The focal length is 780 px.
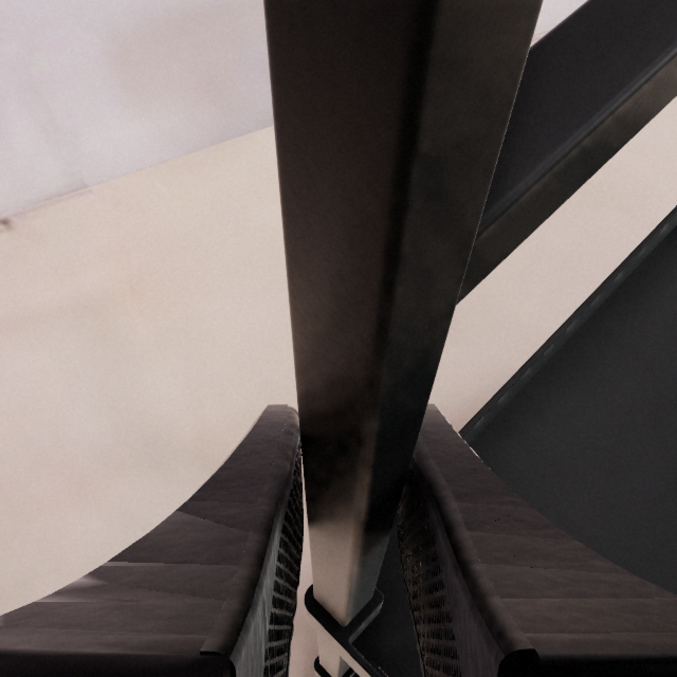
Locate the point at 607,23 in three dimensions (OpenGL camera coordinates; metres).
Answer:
(0.023, 0.027, -0.066)

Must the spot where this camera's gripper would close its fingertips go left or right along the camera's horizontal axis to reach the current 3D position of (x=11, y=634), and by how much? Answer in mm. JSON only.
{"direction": "left", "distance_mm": 26}

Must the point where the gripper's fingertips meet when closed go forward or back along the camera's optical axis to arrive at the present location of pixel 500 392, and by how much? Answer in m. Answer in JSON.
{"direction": "forward", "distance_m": 0.082}

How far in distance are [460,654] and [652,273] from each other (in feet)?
0.663

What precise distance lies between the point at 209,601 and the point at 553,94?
0.164 ft

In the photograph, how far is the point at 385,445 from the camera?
0.078m

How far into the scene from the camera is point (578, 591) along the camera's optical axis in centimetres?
6.6

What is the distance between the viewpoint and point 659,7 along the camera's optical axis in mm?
67

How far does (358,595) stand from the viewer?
0.153m

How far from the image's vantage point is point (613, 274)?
22.3 cm

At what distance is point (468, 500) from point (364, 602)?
0.096m

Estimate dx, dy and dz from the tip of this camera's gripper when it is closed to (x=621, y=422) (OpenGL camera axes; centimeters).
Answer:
(7.9, -0.6, -9.8)

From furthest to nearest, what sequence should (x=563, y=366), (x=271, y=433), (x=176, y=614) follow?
(x=563, y=366), (x=271, y=433), (x=176, y=614)

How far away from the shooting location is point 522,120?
61 mm

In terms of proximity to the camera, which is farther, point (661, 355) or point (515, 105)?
point (661, 355)

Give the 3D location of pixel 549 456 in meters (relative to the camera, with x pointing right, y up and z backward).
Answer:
(0.059, -0.033, -0.217)

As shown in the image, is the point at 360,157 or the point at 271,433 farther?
the point at 271,433

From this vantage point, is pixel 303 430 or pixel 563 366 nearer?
pixel 303 430

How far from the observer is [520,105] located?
0.203 ft

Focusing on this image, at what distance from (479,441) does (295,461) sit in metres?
0.125

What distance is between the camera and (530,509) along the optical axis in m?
0.084

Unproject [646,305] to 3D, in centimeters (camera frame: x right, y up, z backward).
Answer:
(9.5, 1.0, -24.0)

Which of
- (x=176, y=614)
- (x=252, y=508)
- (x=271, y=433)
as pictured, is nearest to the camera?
(x=176, y=614)

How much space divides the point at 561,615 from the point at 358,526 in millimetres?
42

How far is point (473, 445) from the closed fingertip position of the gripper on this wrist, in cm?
10.2

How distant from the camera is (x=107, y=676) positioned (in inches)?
2.00

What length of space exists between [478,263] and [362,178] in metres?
0.022
